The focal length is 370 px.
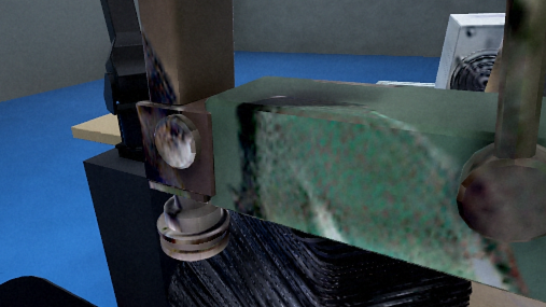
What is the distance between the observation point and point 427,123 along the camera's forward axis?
0.317 feet

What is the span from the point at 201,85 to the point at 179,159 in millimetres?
30

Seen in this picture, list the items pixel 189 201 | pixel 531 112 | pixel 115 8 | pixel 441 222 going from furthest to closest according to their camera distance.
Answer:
pixel 115 8, pixel 189 201, pixel 441 222, pixel 531 112

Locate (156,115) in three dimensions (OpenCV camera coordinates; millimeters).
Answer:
(-43, -13, 130)

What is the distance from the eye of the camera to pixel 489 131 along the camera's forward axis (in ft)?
0.30

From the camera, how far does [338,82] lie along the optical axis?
0.472 feet

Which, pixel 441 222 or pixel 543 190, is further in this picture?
pixel 441 222

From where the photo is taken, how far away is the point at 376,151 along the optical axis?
0.333 ft

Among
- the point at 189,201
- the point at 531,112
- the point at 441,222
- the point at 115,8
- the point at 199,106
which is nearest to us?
the point at 531,112

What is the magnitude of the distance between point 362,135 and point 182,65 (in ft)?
0.21

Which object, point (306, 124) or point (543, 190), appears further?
point (306, 124)

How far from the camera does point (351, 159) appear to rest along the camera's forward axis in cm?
10.5

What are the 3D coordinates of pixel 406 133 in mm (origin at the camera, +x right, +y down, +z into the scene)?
(32, -4, 97)

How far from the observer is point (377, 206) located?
0.11 meters

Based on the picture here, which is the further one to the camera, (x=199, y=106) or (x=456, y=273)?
(x=199, y=106)

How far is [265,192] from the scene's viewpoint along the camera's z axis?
122 mm

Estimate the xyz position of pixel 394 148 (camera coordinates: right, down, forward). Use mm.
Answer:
(30, 0, 99)

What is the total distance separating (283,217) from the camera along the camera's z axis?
121 millimetres

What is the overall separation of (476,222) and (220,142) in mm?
76

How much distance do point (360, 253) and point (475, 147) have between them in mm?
62

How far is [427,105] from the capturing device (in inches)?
4.45

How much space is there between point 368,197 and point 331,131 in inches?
0.84

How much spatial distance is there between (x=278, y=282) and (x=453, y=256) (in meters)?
0.08
